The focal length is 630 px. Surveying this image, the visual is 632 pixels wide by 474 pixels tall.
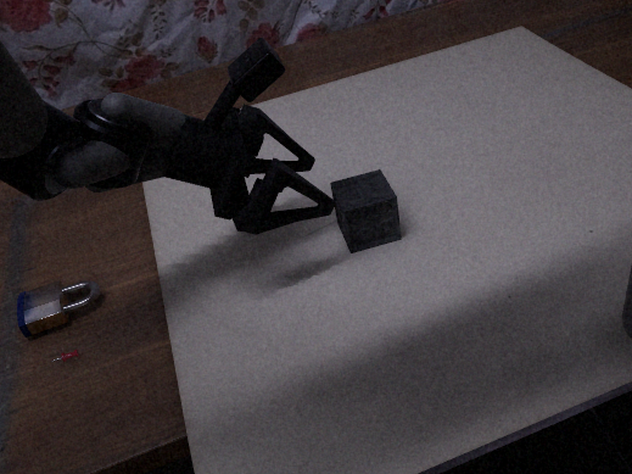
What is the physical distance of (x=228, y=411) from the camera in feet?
1.645

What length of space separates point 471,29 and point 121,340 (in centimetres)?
77.0

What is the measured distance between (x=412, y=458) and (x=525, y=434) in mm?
90

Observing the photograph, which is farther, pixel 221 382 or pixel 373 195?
pixel 373 195

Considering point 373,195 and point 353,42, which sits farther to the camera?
point 353,42

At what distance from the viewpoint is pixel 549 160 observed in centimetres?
69.2

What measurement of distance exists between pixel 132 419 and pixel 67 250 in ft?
0.921

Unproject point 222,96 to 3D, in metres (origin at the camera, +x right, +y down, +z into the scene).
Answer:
(-0.078, -0.117, 0.527)

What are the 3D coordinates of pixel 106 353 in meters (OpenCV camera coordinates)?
(-0.194, 0.108, 0.593)

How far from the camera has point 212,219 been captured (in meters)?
0.711

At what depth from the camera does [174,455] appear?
514 millimetres

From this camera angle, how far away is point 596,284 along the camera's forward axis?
0.539 meters

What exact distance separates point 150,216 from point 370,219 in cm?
27.8

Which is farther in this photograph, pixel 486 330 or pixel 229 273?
pixel 229 273

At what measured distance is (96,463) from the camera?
50.1cm

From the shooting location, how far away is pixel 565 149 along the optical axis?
703mm

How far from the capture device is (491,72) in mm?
879
